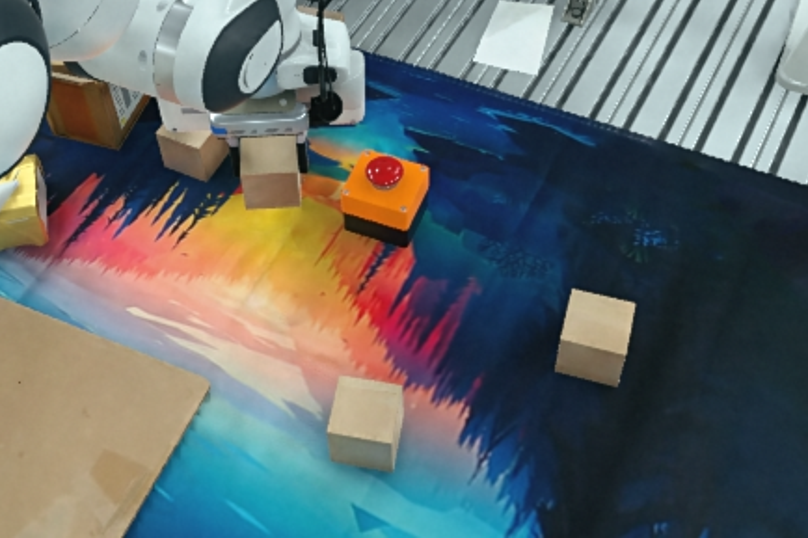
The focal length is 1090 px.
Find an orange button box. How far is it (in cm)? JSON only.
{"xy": [386, 185], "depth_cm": 111.6}
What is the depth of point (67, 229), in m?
1.221
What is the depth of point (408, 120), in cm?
127.6
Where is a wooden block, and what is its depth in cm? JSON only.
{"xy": [360, 429], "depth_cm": 96.1}
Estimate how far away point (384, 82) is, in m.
1.320
